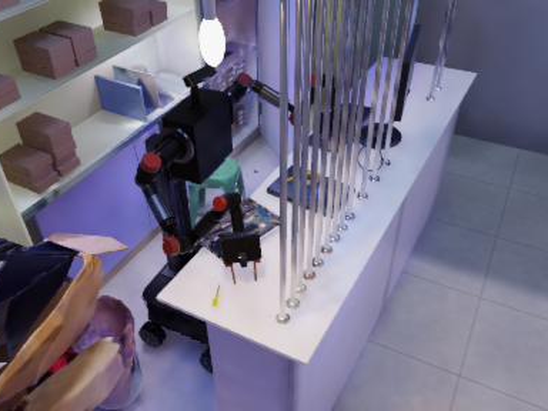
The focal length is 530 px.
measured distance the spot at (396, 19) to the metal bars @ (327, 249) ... 0.9 meters
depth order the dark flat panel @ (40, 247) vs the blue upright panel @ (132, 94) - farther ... The blue upright panel
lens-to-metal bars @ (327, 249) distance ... 2.1 meters
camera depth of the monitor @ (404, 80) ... 2.3 meters
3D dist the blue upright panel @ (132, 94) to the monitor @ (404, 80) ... 1.6 meters
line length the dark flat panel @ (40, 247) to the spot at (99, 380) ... 0.6 meters
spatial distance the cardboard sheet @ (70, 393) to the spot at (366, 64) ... 1.7 meters
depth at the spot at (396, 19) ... 2.0 meters
